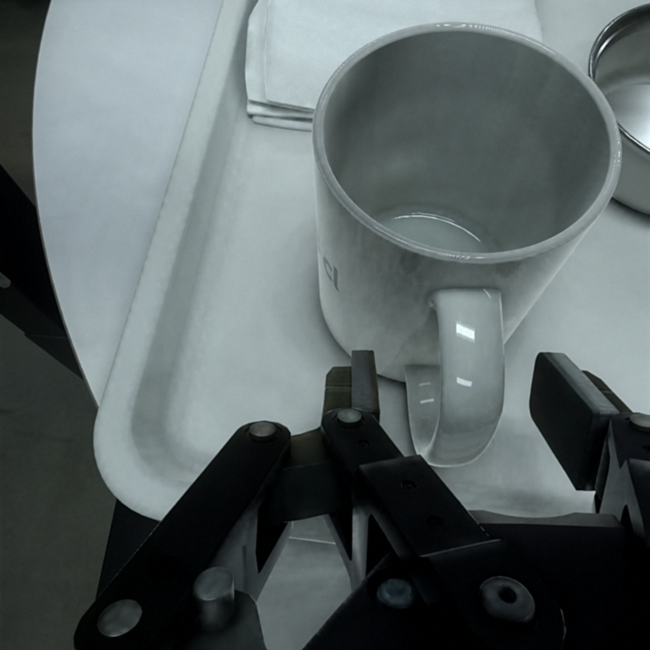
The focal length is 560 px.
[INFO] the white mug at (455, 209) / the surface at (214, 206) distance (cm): 10.5
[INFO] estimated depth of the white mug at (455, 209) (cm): 23.9
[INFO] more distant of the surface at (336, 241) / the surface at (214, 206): surface at (214, 206)
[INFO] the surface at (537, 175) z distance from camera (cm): 19.1
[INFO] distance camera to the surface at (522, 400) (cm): 21.8
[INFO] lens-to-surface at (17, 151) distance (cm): 122.1
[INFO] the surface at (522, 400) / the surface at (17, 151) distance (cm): 131.5
